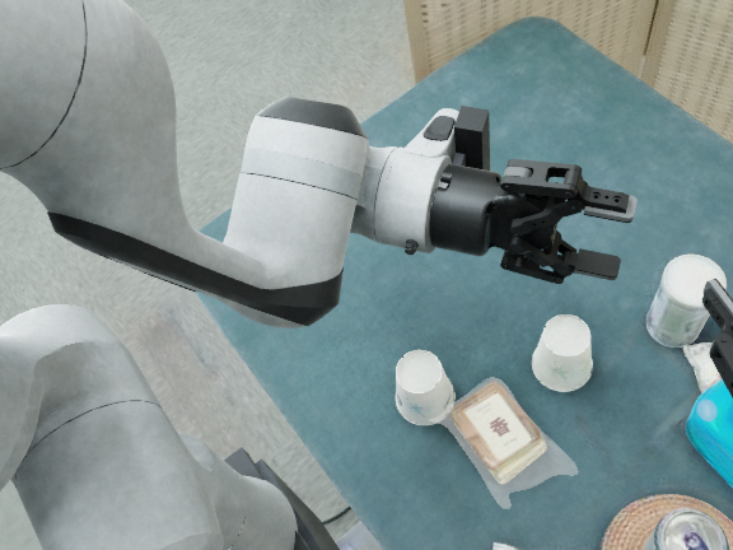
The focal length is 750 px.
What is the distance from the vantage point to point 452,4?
1.49 m

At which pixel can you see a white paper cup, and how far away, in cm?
(558, 363), 83.7 cm

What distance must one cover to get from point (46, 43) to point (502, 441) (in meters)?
0.64

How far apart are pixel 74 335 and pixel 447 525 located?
47.5 centimetres

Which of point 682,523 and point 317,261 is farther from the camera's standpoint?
point 682,523

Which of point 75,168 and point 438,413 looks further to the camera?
point 438,413

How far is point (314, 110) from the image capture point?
574 mm

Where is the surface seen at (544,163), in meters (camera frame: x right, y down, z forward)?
(0.139, -0.087, 0.585)

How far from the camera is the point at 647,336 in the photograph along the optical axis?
0.90 metres

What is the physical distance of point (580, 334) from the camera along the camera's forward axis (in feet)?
2.74

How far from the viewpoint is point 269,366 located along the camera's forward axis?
96.3 cm

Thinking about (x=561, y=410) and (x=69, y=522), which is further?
(x=561, y=410)

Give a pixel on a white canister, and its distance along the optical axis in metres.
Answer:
(672,334), 0.869 metres

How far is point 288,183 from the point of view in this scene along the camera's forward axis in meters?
0.56

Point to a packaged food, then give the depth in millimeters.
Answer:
[502,462], 824 millimeters

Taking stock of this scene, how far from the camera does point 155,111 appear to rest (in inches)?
16.01

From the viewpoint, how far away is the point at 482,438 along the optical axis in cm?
83.6

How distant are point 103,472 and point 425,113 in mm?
786

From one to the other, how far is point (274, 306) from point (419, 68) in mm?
1193

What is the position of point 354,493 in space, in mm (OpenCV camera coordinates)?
(-14, 251, 865)
